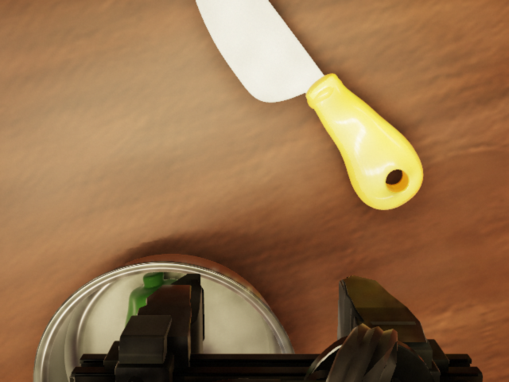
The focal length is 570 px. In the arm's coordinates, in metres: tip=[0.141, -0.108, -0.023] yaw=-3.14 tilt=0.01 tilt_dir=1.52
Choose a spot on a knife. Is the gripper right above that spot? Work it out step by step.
Knife: at (270, 68)
Spot straight below the gripper: (267, 262)
Error right in the image: about 0.001 m
Error up in the image: about 0.076 m
Image right, in the arm's axes = (cos(yaw), sin(yaw)) = (cos(-3.14), sin(-3.14)) = (-1.000, -0.002)
Image up, in the arm's axes = (-sin(yaw), cos(yaw)) = (0.002, -1.000)
Move = error right * image right + error up * image up = 0.001 * (-1.000, -0.002) + 0.076 * (0.002, -1.000) = (-0.001, -0.076) m
Target = tip + move = (0.141, -0.108) + (-0.001, -0.076) = (0.140, -0.184) m
Length of the move = sqrt((-0.001)^2 + (-0.076)^2) = 0.076 m
Lined up (within 0.02 m)? 0.076 >= 0.02, so no
